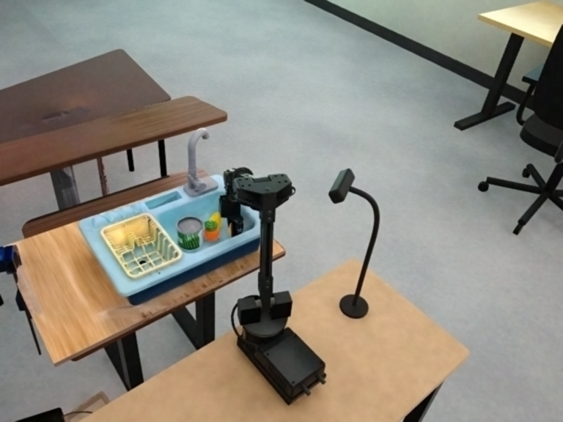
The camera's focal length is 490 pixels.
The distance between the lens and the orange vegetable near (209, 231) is 121.9cm.
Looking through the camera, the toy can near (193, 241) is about 118.4cm away.
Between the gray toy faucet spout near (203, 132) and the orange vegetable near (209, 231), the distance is 25.1cm.
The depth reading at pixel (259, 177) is 89.7cm.
